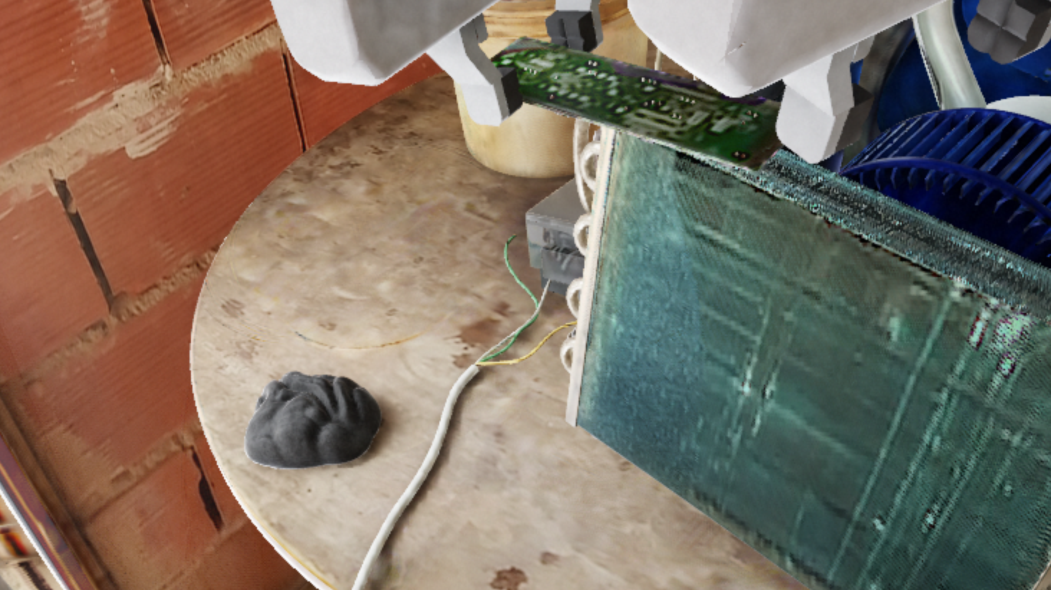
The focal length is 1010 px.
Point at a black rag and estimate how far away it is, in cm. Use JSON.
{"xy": [332, 419], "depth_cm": 75.3}
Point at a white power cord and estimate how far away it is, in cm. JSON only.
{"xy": [438, 438], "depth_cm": 74.9}
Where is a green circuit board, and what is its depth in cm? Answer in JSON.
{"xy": [753, 137], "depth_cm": 36.4}
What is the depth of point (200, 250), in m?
1.209
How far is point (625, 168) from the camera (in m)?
0.531
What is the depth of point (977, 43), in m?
0.303
